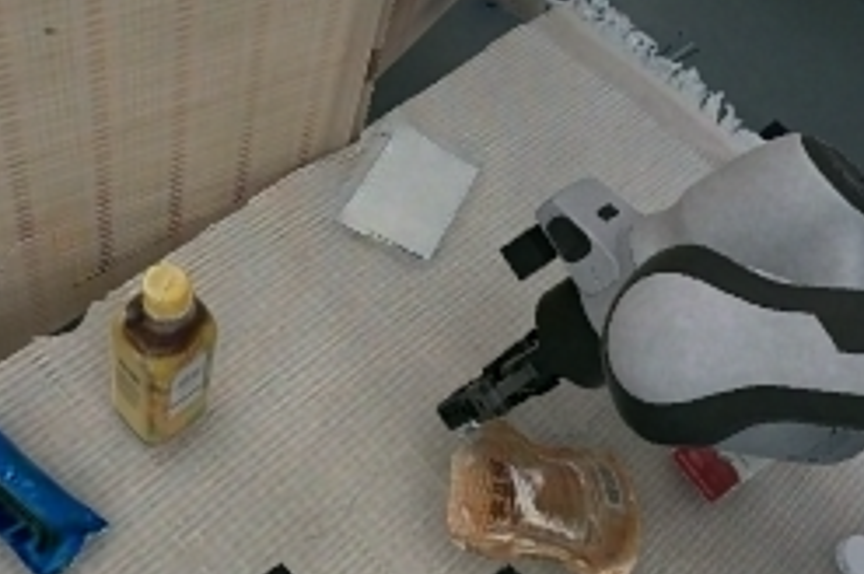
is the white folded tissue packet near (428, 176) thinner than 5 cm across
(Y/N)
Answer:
N.
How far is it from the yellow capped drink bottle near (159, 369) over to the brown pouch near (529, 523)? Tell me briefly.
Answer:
They're about 28.3 cm apart.
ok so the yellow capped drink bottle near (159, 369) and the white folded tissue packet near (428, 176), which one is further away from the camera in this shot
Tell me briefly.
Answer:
My answer is the white folded tissue packet.
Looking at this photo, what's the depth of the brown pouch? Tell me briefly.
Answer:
Depth: 77.1 cm.
